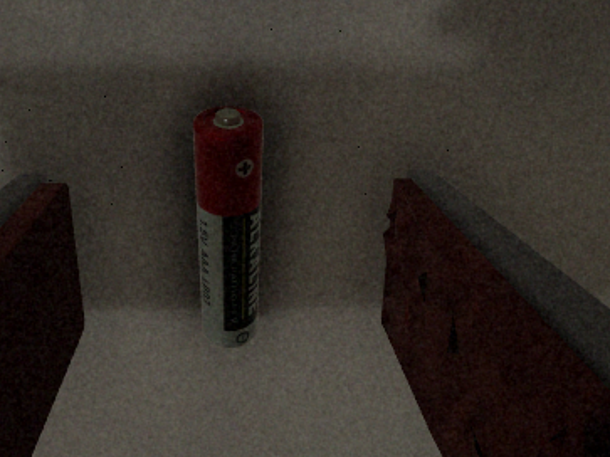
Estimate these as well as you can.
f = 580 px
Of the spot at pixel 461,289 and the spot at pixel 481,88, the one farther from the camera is the spot at pixel 481,88.
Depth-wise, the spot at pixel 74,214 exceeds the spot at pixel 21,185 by 2.9 cm.
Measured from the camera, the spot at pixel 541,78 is 9.0 cm away.
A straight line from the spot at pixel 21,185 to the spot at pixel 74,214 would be 3.0 cm long.
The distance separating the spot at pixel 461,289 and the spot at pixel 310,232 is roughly 5.2 cm.
